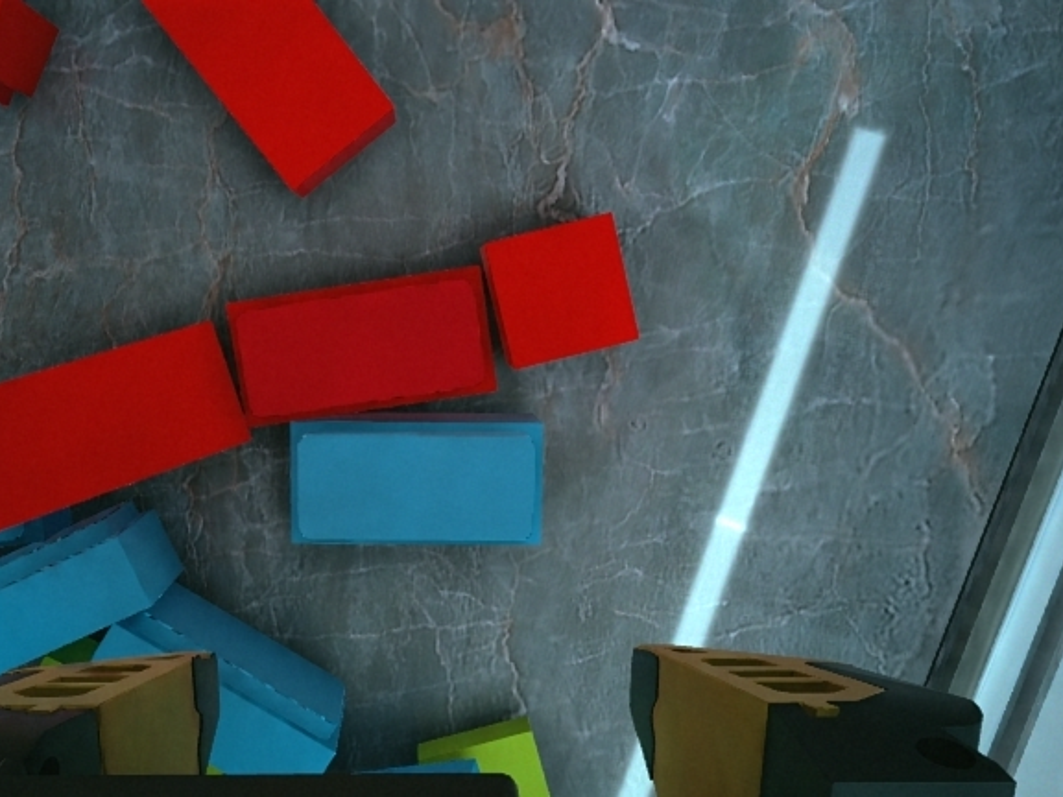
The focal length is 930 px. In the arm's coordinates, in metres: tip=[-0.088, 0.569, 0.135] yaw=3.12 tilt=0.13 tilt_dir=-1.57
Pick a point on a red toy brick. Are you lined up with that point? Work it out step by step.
Red toy brick: pixel (139, 427)
Spot straight below the gripper: (424, 548)
Error right in the picture ≈ -0.069 m
Error up in the picture ≈ 0.039 m
Picture right, in the arm's axes = (cos(yaw), sin(yaw)) = (cos(3.12), sin(3.12)) = (-1.000, 0.022)
Picture up, in the arm's axes = (-sin(yaw), cos(yaw)) = (-0.022, -1.000)
Move = error right × picture right + error up × picture up = -0.069 × (-1.000, 0.022) + 0.039 × (-0.022, -1.000) = (0.068, -0.041) m
Goal = tip + move = (-0.088, 0.569) + (0.068, -0.041) = (-0.020, 0.528) m
Distance to move = √(0.068² + (-0.041)²) = 0.079 m
Lined up (within 0.02 m)? 0.079 ≥ 0.02, so no
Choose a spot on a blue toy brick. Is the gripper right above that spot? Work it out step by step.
Blue toy brick: pixel (355, 480)
Spot straight below the gripper: (424, 548)
Error right in the picture ≈ -0.018 m
Error up in the picture ≈ 0.025 m
Picture right, in the arm's axes = (cos(yaw), sin(yaw)) = (cos(3.12), sin(3.12)) = (-1.000, 0.022)
Picture up, in the arm's axes = (-sin(yaw), cos(yaw)) = (-0.022, -1.000)
Move = error right × picture right + error up × picture up = -0.018 × (-1.000, 0.022) + 0.025 × (-0.022, -1.000) = (0.017, -0.025) m
Goal = tip + move = (-0.088, 0.569) + (0.017, -0.025) = (-0.071, 0.544) m
Distance to move = √(0.017² + (-0.025)²) = 0.030 m
Lined up (within 0.02 m)? 0.030 ≥ 0.02, so no
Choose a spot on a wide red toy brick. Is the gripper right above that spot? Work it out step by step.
Wide red toy brick: pixel (290, 115)
Spot straight below the gripper: (424, 548)
Error right in the picture ≈ -0.032 m
Error up in the picture ≈ 0.112 m
Picture right, in the arm's axes = (cos(yaw), sin(yaw)) = (cos(3.12), sin(3.12)) = (-1.000, 0.022)
Picture up, in the arm's axes = (-sin(yaw), cos(yaw)) = (-0.022, -1.000)
Move = error right × picture right + error up × picture up = -0.032 × (-1.000, 0.022) + 0.112 × (-0.022, -1.000) = (0.030, -0.113) m
Goal = tip + move = (-0.088, 0.569) + (0.030, -0.113) = (-0.058, 0.456) m
Distance to move = √(0.030² + (-0.113)²) = 0.117 m
Lined up (within 0.02 m)? 0.117 ≥ 0.02, so no
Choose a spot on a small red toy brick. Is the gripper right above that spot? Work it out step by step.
Small red toy brick: pixel (543, 307)
Spot straight below the gripper: (424, 548)
Error right in the picture ≈ 0.029 m
Error up in the picture ≈ 0.067 m
Picture right, in the arm's axes = (cos(yaw), sin(yaw)) = (cos(3.12), sin(3.12)) = (-1.000, 0.022)
Picture up, in the arm's axes = (-sin(yaw), cos(yaw)) = (-0.022, -1.000)
Move = error right × picture right + error up × picture up = 0.029 × (-1.000, 0.022) + 0.067 × (-0.022, -1.000) = (-0.030, -0.066) m
Goal = tip + move = (-0.088, 0.569) + (-0.030, -0.066) = (-0.118, 0.503) m
Distance to move = √((-0.030)² + (-0.066)²) = 0.072 m
Lined up (within 0.02 m)? 0.072 ≥ 0.02, so no
